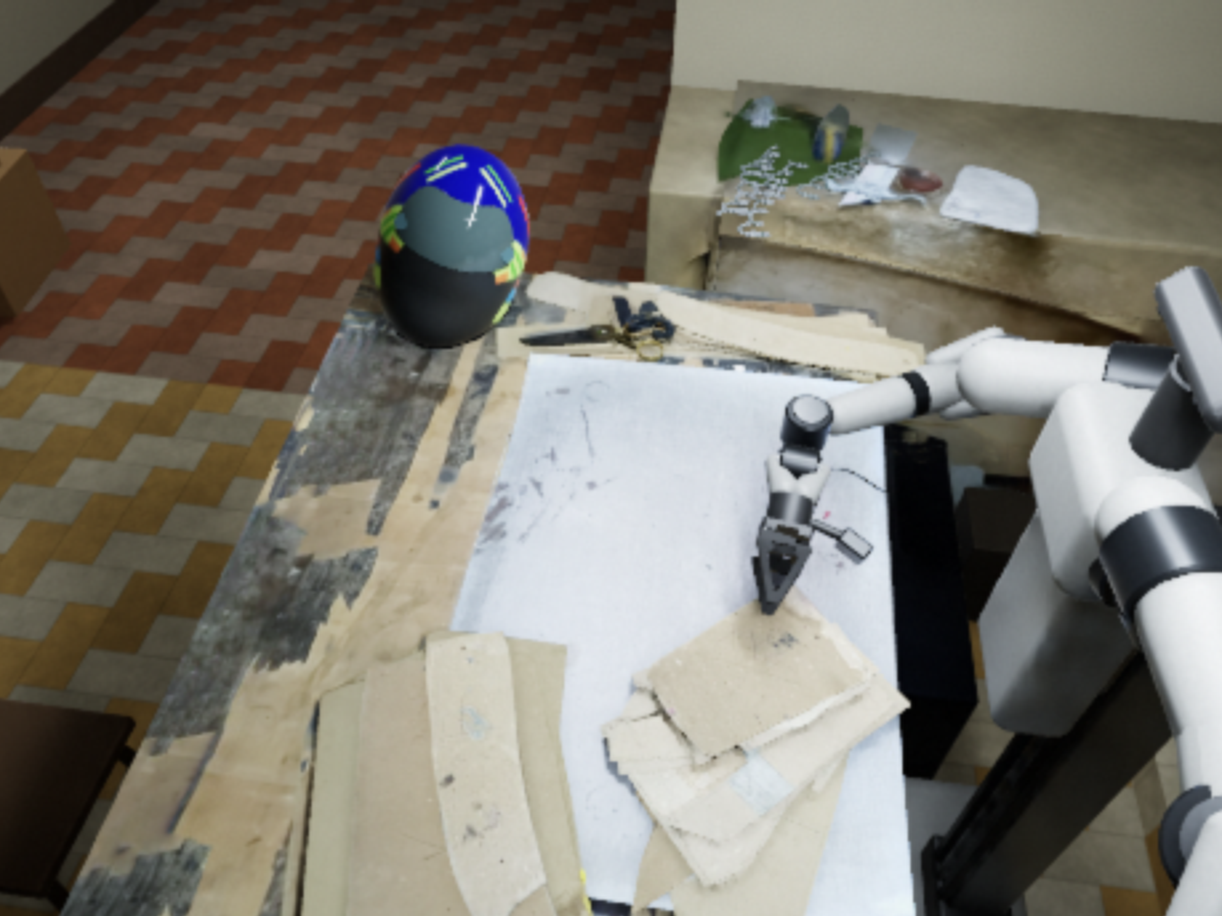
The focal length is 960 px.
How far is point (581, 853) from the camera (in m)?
1.052
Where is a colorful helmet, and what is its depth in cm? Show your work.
Pixel: (453, 214)
Endpoints: (452, 147), (452, 348)
Size in pixels = 348 - 147 = 201 px
Physical size ≈ 31.9 cm
Distance = focal length × physical size / size in pixels = 960 × 31.9 / 201 = 152.4 cm
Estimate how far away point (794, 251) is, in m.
1.916
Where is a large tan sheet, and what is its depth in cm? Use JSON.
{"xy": [541, 744], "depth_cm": 113.4}
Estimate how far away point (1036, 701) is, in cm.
107.9
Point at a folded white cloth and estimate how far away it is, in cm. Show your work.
Pixel: (983, 198)
Endpoints: (952, 191), (1038, 206)
Size in pixels = √((1038 - 952)² + (206 - 191)²) = 87 px
Physical size ≈ 15.8 cm
Distance = focal length × physical size / size in pixels = 960 × 15.8 / 87 = 174.3 cm
